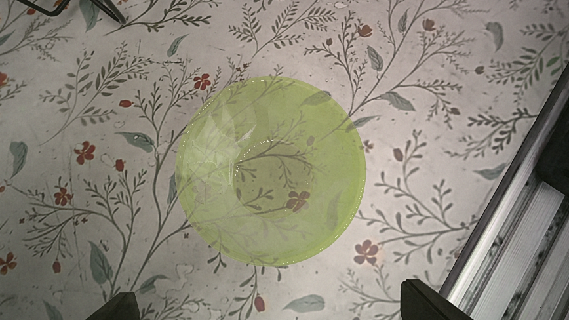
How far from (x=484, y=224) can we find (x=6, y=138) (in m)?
0.38

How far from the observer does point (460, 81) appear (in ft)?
0.73

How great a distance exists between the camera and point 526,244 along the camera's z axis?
207mm

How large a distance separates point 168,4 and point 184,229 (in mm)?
187

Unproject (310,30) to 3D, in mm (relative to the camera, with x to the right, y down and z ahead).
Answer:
(22, -111, 223)

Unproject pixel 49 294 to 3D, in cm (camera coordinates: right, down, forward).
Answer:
(-16.7, 9.6, 19.2)

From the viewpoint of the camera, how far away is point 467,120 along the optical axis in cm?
21.8

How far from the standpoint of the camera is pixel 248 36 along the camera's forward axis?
8.68 inches

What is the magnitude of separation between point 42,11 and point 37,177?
0.394ft

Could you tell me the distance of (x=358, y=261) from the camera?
202mm

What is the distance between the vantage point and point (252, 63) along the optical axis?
218 mm

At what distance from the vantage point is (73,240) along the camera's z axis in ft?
0.65

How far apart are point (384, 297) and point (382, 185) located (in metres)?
0.08

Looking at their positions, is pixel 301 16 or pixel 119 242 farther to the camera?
pixel 301 16

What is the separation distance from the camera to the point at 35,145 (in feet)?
0.67

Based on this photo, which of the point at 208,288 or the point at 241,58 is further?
the point at 241,58
